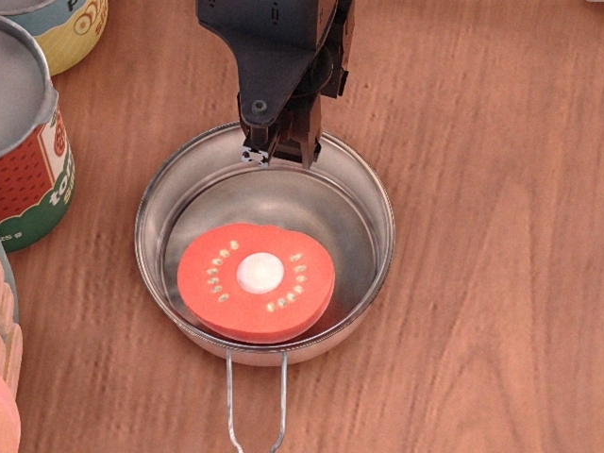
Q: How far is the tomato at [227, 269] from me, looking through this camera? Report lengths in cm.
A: 100.3 centimeters
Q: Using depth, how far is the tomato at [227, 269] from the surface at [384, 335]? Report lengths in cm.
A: 6.8 centimeters
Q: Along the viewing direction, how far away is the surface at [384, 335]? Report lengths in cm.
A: 102.2 centimeters
